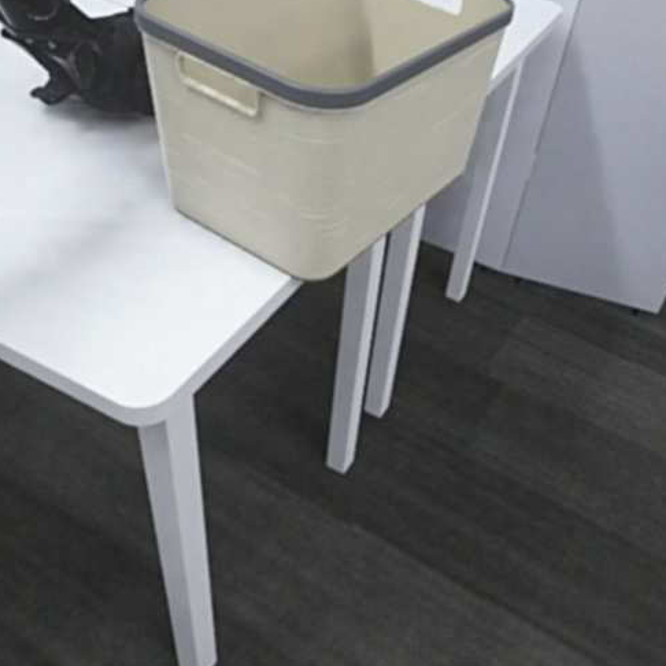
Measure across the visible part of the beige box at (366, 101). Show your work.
Physical size: about 35.6 cm
Edges: (161, 143), (491, 77)
Size in the image = sqrt((491 - 161)^2 + (143 - 77)^2) = 337 px
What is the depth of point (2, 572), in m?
1.20
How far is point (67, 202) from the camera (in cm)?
76.2
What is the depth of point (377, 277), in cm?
113.5
